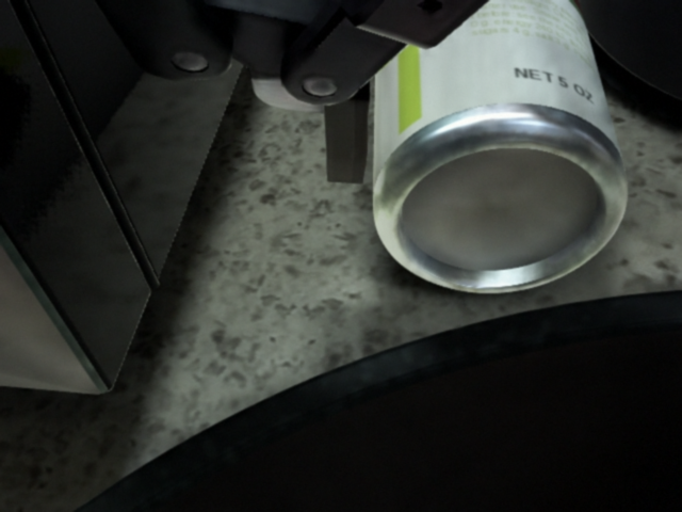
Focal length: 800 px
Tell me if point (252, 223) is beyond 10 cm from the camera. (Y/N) Y
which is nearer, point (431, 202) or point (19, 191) Point (19, 191)
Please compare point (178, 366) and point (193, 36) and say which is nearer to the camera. Point (193, 36)
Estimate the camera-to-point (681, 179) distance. 20.5 cm
